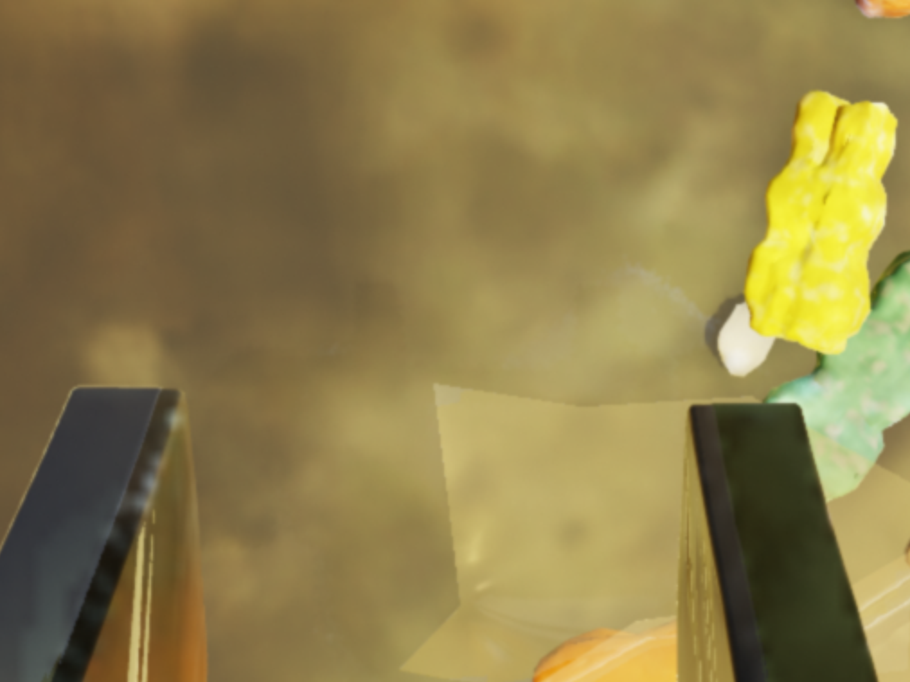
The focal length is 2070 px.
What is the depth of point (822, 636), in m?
0.099
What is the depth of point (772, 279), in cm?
22.5
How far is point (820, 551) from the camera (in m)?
0.107
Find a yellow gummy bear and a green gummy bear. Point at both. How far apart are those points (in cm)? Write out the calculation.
Yellow gummy bear: at (817, 204), depth: about 22.3 cm
Green gummy bear: at (901, 344), depth: about 22.5 cm
Offset across the image: about 1.8 cm
Depth offset = 22.5 - 22.3 = 0.2 cm
Distance = sqrt(offset across the image^2 + depth offset^2) = sqrt(1.8^2 + 0.2^2) = 1.8 cm
